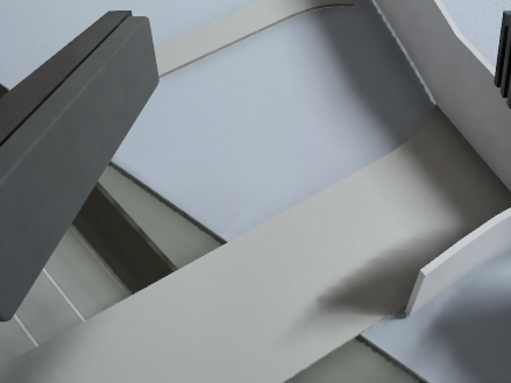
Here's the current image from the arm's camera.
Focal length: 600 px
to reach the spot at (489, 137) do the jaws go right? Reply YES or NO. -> YES.
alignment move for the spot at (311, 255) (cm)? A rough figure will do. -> Left: 1 centimetre and down: 13 centimetres.
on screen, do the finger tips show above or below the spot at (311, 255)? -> In the photo, the finger tips are above the spot at (311, 255).
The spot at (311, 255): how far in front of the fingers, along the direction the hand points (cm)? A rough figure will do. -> ~10 centimetres.
